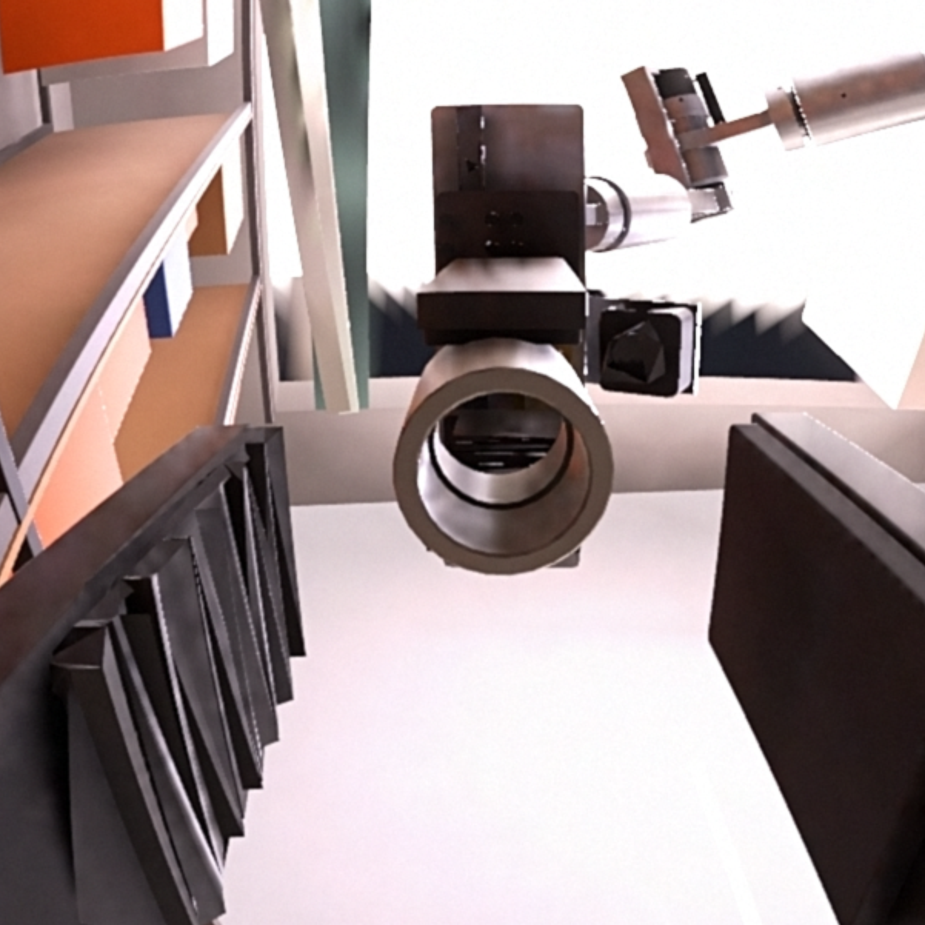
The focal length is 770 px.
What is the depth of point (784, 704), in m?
0.063
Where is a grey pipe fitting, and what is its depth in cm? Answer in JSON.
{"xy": [539, 508], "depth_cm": 12.7}
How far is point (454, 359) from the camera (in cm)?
12.0
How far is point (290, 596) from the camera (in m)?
0.083
